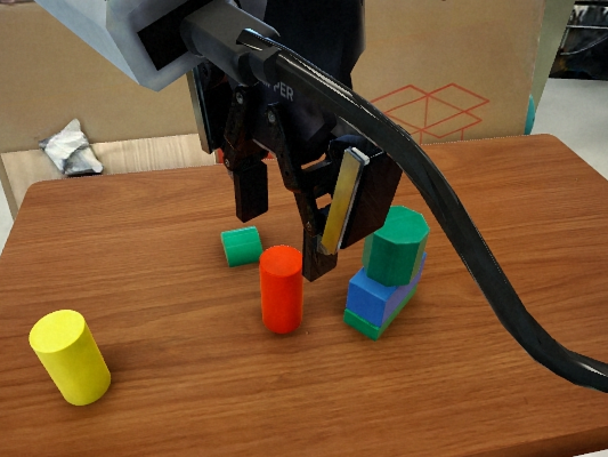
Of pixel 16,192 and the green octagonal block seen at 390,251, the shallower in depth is the green octagonal block seen at 390,251.
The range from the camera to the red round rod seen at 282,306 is 320 mm.
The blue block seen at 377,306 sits 318 mm from the camera.
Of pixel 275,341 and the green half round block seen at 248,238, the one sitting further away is the green half round block seen at 248,238.
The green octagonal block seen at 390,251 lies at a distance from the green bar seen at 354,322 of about 71 mm.
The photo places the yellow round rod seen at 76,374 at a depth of 275 mm.
